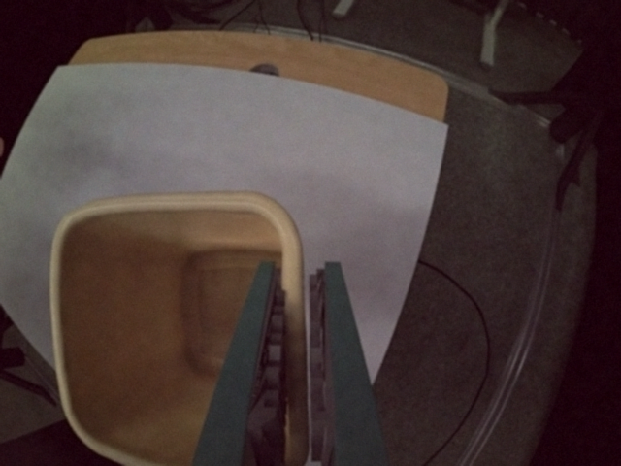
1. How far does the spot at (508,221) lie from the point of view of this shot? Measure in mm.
About 884mm.
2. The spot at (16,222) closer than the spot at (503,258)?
Yep.
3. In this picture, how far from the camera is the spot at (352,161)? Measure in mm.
It's roughly 294mm from the lens.
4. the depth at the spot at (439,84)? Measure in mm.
329mm or so.
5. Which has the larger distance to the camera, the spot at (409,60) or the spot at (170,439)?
The spot at (409,60), by depth.
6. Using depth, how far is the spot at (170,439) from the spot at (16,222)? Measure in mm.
I'd say 564mm.
